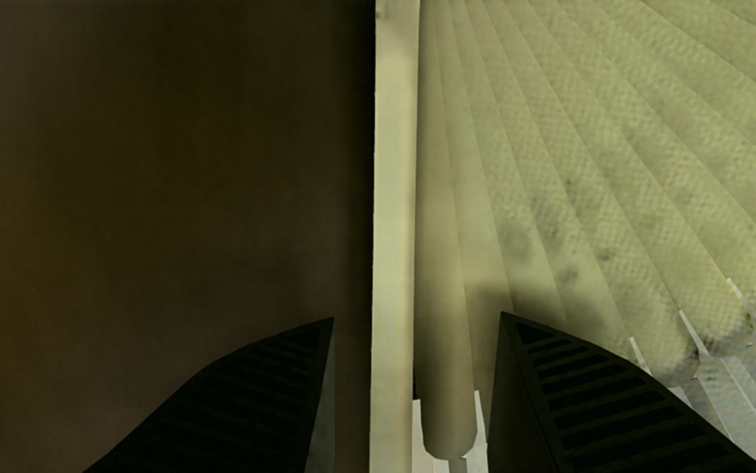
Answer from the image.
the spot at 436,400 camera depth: 14 cm
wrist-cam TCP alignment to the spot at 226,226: Left 3 cm / up 1 cm
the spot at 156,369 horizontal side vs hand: Left
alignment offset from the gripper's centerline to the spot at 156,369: Left 5 cm / down 2 cm
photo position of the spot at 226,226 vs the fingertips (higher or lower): Higher
